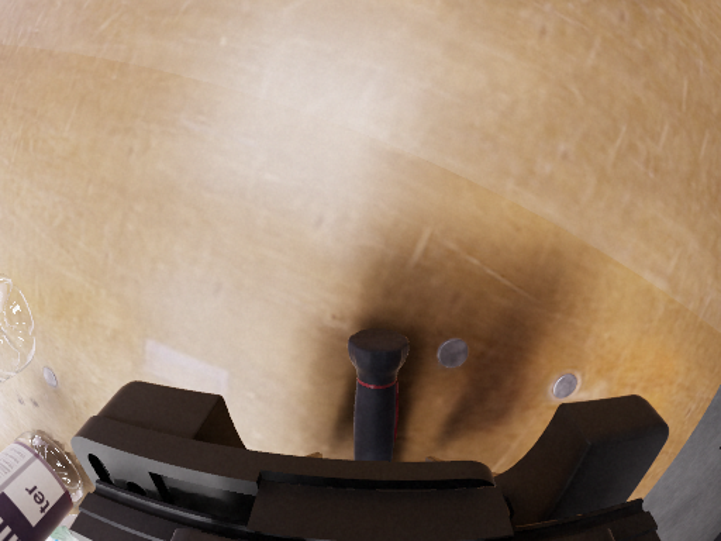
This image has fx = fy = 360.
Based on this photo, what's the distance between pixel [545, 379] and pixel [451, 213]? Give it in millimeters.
My estimate is 90mm.

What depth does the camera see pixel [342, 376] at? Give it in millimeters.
Close to 150mm.

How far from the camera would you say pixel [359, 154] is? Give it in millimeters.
It's roughly 131mm from the lens.

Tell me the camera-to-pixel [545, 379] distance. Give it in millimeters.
Looks like 148mm.

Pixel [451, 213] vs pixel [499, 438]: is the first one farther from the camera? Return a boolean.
False

